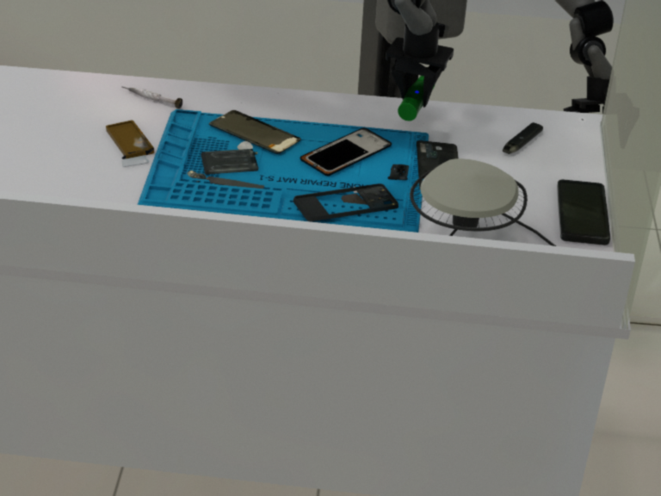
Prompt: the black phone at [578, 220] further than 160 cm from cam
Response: Yes

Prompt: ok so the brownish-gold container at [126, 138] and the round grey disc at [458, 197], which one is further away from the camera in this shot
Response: The brownish-gold container

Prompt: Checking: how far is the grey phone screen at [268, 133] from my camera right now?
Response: Approximately 218 cm

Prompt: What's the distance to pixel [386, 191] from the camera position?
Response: Approximately 205 cm

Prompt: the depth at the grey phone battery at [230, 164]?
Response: Approximately 209 cm

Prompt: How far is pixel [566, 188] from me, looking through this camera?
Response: Approximately 207 cm

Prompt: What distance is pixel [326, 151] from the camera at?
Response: Approximately 214 cm

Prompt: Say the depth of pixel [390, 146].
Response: Approximately 217 cm

